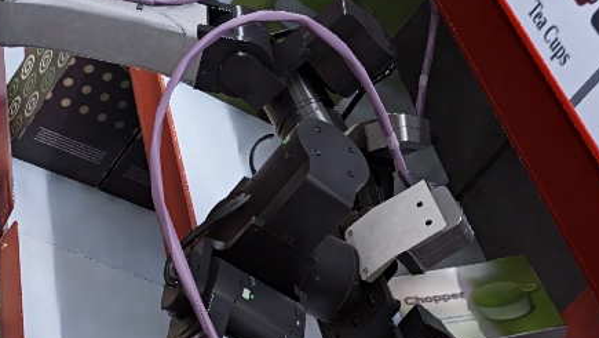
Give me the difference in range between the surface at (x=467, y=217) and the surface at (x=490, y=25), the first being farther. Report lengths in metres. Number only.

0.753

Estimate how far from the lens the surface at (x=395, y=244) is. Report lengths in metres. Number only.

0.860

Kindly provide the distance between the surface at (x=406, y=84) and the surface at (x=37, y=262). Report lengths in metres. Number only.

0.657

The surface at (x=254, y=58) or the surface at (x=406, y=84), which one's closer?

surface at (x=254, y=58)

